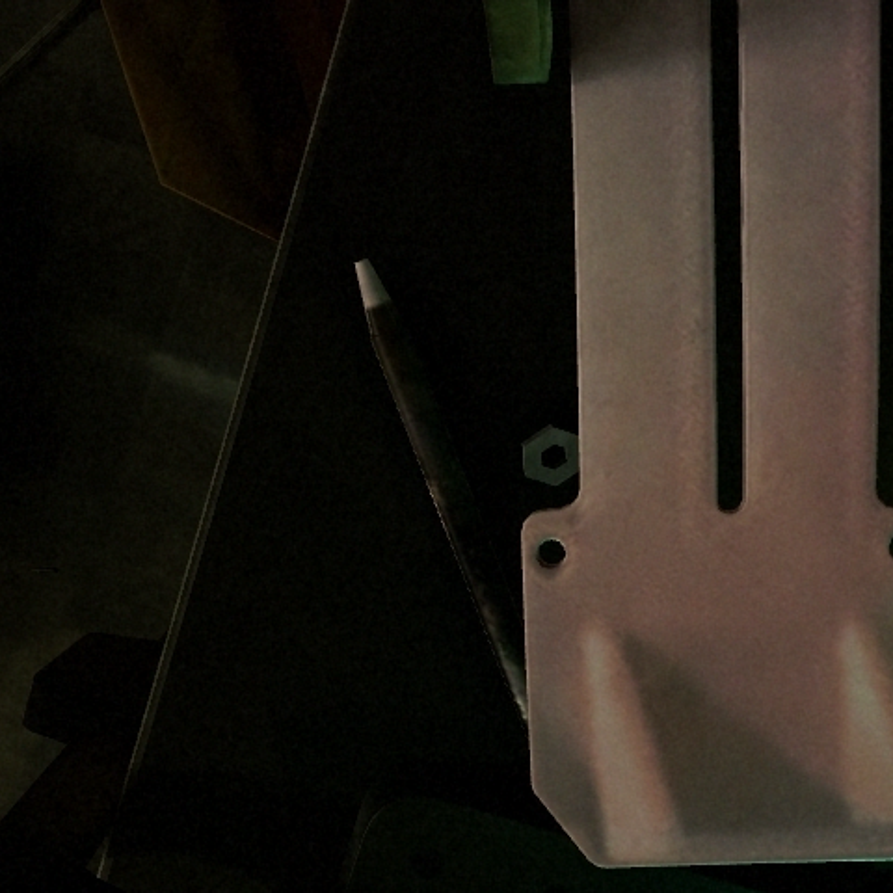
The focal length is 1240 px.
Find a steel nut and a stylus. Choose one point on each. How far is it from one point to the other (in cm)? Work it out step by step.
Steel nut: at (547, 471), depth ~ 22.4 cm
Stylus: at (497, 618), depth ~ 22.6 cm
Gap in the image plane ~ 2.8 cm
Depth gap = 22.6 - 22.4 = 0.2 cm
Straight-line distance = sqrt(gap in the image plane**2 + depth gap**2) = sqrt(2.8**2 + 0.2**2) = 2.8 cm
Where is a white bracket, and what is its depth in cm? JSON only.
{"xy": [750, 644], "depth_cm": 17.0}
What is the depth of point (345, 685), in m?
0.235
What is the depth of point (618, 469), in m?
0.166
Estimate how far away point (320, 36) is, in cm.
87.5
